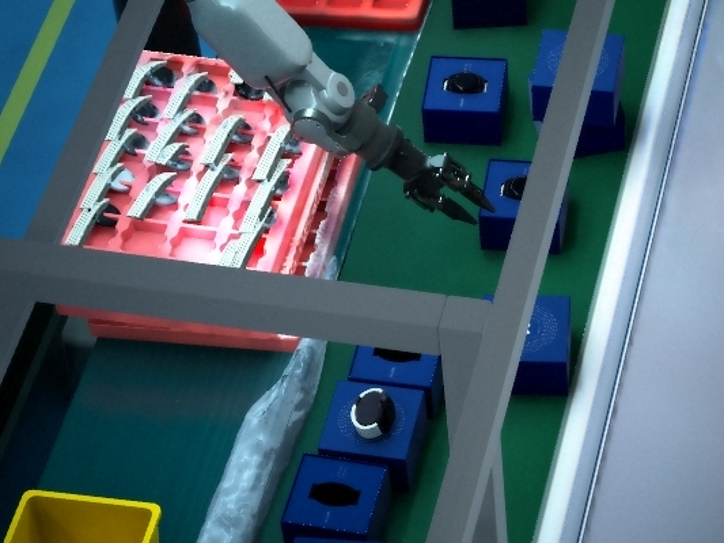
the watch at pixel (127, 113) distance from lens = 4.09 metres
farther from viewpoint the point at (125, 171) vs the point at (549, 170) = The point at (125, 171)
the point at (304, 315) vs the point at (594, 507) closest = The point at (304, 315)
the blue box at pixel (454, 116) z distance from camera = 4.13 metres
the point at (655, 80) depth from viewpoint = 4.22 metres
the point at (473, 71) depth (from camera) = 4.18 metres
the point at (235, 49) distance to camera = 3.71 metres
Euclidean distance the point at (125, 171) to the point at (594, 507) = 0.90 metres
